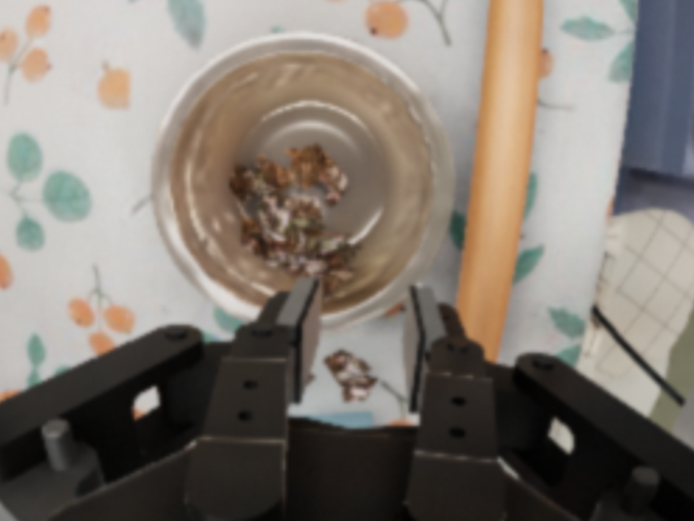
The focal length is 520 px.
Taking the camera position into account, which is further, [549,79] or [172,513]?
[549,79]

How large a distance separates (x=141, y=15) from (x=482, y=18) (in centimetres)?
17.9

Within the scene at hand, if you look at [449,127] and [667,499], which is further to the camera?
[449,127]

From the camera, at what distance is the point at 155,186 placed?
22.5 centimetres

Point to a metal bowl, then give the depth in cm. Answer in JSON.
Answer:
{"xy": [256, 110], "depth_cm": 24.7}

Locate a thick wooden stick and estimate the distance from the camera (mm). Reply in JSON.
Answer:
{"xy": [507, 51], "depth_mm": 214}

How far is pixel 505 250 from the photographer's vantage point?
239 millimetres

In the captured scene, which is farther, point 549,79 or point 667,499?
point 549,79

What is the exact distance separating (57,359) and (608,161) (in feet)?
1.18

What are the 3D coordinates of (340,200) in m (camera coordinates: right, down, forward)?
(-0.004, -0.030, 0.264)

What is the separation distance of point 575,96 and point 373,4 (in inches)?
4.39

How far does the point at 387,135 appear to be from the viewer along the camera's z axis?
240 millimetres

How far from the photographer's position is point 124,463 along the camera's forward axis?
9.2cm

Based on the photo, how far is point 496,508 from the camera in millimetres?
55

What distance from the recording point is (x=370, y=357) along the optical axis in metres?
0.29

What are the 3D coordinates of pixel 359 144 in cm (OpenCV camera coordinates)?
(0.6, -5.8, 25.5)

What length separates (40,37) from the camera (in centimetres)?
25.1

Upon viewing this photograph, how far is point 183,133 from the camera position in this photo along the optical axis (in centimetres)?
22.1

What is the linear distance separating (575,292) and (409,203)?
4.34 inches
